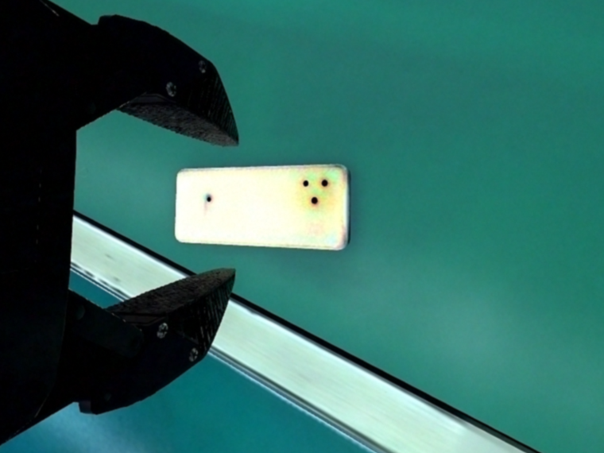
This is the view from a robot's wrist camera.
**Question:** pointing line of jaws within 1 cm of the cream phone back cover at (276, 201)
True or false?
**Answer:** false

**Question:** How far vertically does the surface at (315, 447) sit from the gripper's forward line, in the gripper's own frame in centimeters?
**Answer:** Around 14.0 cm down, I think.

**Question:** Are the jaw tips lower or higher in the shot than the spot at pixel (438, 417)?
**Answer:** In the shot, the jaw tips appear higher than the spot at pixel (438, 417).

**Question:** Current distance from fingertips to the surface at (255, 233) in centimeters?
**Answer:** My estimate: 2.2 cm.

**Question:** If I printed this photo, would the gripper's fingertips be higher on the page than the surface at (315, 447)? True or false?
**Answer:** True.

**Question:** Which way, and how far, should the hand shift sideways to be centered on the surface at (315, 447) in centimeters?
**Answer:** Roughly 4.5 cm to the right for the surface at (315, 447).

